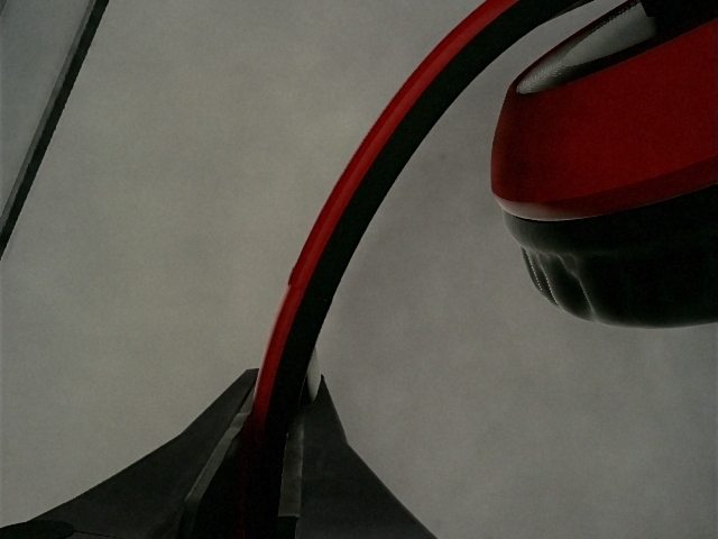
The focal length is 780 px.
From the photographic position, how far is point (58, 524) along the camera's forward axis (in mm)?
78

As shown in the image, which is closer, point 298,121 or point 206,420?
point 206,420

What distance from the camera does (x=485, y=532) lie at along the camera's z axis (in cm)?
20.3

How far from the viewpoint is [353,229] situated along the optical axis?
12.0 cm

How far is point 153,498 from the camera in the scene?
88 mm

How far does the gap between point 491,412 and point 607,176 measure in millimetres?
111

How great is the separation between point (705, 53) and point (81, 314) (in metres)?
0.155

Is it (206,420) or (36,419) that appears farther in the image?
(36,419)

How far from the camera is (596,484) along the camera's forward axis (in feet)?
0.677

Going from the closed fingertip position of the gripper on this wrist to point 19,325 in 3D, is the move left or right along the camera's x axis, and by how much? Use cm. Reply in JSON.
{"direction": "left", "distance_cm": 7.0}

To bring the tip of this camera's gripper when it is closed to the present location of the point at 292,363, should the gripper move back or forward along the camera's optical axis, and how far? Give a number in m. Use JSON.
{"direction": "back", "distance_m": 0.023}

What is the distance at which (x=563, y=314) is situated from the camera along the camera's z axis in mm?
207

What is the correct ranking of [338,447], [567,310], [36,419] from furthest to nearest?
[36,419], [567,310], [338,447]

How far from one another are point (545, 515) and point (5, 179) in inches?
6.70

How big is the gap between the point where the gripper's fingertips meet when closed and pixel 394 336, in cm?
6.3

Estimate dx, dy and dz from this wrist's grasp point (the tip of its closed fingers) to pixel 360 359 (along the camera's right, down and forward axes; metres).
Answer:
(0.015, 0.006, 0.057)

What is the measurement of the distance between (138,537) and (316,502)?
0.021 m

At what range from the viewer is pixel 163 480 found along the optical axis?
9.4 cm

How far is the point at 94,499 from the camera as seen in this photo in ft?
0.286

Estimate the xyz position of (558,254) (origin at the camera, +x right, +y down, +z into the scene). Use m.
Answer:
(0.030, -0.002, 0.119)

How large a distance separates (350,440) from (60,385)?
0.244 ft

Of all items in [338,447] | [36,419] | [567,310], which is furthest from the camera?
[36,419]

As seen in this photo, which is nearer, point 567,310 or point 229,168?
point 567,310

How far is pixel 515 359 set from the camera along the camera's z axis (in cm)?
20.6

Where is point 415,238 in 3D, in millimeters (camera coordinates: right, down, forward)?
(15, -8, 205)

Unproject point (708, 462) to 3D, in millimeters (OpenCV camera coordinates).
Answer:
(93, 51, 209)

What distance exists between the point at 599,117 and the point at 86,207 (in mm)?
137
